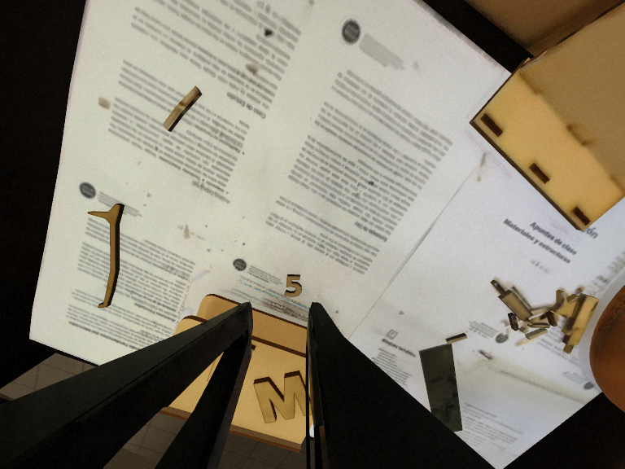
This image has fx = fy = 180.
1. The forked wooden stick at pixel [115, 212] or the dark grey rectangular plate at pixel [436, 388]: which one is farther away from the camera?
the dark grey rectangular plate
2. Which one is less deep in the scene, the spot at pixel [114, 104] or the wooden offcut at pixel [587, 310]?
the spot at pixel [114, 104]
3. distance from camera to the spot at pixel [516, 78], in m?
about 0.090 m
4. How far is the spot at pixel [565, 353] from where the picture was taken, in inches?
about 5.5 in
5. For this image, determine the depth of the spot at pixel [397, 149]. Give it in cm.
about 10.1 cm
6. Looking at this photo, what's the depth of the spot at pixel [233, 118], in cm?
about 9.7 cm
